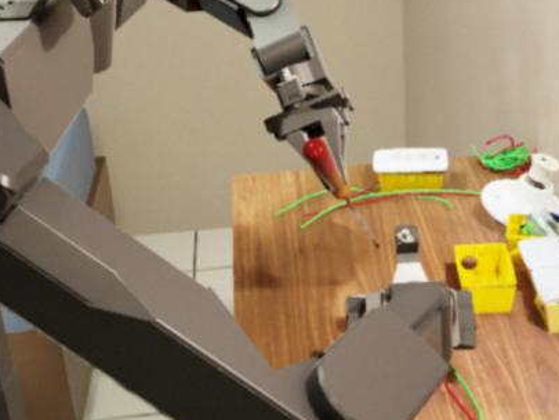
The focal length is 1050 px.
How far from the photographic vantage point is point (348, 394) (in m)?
0.773

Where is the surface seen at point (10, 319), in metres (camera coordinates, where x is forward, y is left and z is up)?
(2.393, 0.609, -0.248)

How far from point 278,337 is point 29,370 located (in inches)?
48.75

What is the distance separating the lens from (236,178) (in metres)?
1.808

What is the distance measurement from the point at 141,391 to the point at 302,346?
578 millimetres

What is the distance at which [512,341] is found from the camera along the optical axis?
1.306 meters

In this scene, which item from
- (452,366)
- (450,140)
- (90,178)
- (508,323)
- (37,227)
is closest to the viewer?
(37,227)

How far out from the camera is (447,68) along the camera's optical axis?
249.7 centimetres

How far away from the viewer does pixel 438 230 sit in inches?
62.47

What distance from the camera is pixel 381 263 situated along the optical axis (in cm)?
150.8

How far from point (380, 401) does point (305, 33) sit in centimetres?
58.5

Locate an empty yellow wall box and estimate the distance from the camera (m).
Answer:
(493,275), 1.449 m

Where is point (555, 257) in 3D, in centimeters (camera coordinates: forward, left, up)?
(137.3, -36.3, -6.3)

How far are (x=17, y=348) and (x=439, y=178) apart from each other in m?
1.168

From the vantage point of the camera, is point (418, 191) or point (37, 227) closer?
point (37, 227)

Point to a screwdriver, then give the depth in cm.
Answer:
(325,163), 118.0 cm

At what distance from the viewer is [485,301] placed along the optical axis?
1359mm

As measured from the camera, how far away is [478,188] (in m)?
1.706

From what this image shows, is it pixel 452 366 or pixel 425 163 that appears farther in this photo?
pixel 425 163
